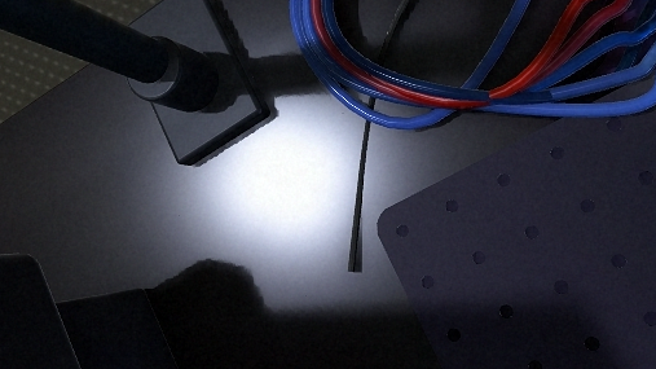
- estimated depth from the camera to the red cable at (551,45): 0.277 metres
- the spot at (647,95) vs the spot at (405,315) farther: the spot at (405,315)
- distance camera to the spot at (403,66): 0.323 metres
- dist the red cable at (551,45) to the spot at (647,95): 0.043 metres
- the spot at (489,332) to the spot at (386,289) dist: 0.053 metres
